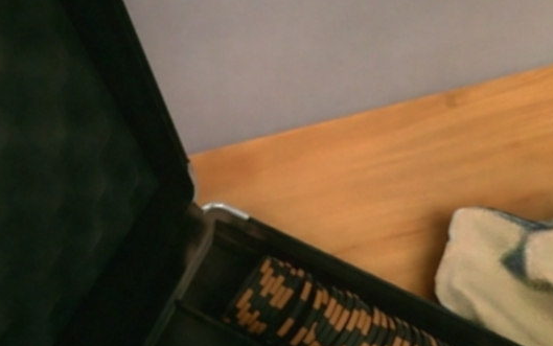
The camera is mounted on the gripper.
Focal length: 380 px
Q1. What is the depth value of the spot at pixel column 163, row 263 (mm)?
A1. 170 mm

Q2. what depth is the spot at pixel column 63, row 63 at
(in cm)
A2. 12.1 cm

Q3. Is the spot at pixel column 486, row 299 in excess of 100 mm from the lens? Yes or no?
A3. yes

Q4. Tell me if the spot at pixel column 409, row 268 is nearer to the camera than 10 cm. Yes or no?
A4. no

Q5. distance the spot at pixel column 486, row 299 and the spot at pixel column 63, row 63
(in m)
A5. 0.226 m

